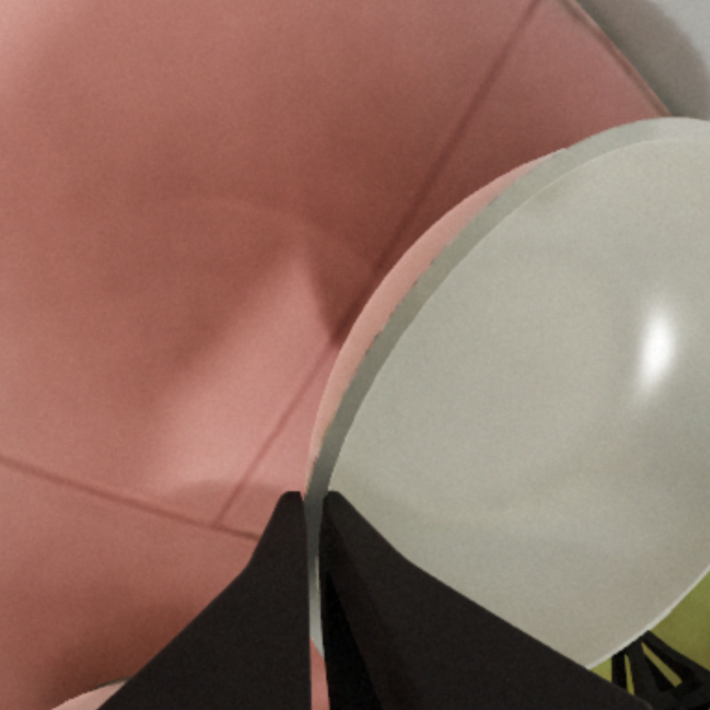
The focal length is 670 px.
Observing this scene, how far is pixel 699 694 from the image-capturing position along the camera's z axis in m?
0.387

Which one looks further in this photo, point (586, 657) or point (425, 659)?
point (586, 657)

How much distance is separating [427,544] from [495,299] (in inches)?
2.84

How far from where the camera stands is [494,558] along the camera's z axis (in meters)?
0.197

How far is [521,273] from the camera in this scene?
169 millimetres

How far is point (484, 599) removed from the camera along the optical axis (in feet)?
0.622

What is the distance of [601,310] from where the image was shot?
18.5cm

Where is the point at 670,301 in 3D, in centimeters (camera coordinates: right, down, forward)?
(9.4, -1.4, 18.4)

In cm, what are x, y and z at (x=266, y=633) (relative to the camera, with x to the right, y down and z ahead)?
(-0.8, 2.8, 6.3)

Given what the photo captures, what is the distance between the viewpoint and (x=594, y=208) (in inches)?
6.36

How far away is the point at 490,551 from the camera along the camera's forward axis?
19.7 centimetres

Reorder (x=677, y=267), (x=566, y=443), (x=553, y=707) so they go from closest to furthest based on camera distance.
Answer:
(x=553, y=707) → (x=677, y=267) → (x=566, y=443)

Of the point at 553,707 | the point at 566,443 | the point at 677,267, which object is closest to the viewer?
the point at 553,707

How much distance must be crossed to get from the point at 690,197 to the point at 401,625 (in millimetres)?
135

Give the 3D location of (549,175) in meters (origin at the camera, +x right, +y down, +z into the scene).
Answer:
(0.032, -0.028, 0.102)

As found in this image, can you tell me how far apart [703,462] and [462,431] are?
0.272 ft

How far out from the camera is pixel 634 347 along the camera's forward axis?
194mm

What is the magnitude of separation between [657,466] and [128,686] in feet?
0.623

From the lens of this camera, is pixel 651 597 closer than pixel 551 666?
No

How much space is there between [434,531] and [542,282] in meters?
0.076

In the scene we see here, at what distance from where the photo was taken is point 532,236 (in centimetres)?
16.4

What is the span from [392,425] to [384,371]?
0.017 m

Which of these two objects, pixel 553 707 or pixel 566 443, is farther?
pixel 566 443
